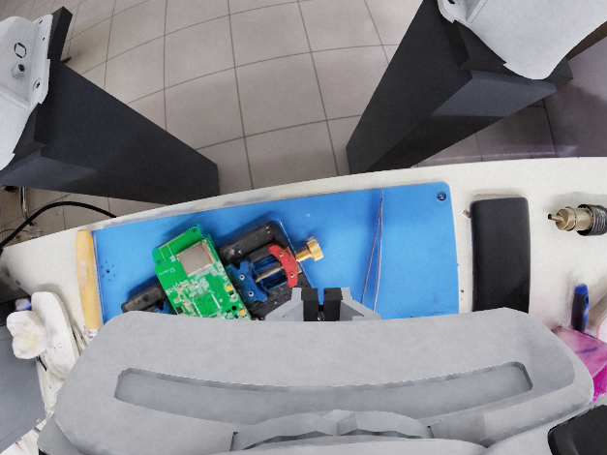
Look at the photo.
How far from the camera would you say the black phone at (501, 288) is? (in cm) Roughly is fine. Leave out the unit.
22
So how far is the black phone at (501, 288) from the white shallow shell at (62, 343)? (in cm) Roughly is fine. Leave out the unit.
46
How far does the camera sit from the black board holder at (234, 254)? (in cm) Roughly is fine. Leave out the unit.
21
Tell me the distance from the camera to the crumpled tissue at (31, 322). (in cm) Roughly is fine. Leave out the unit.
20
Estimate depth: the green circuit board at (199, 285). (in cm) Roughly is fine. Leave out the unit.
21
Work out how far the point at (493, 58) is from the camera's viewpoint. (in cm) Roughly is fine. Leave out the unit.
20
What is the distance between the camera and the white shallow shell at (62, 343)? (in cm) Roughly is fine. Leave out the unit.
22
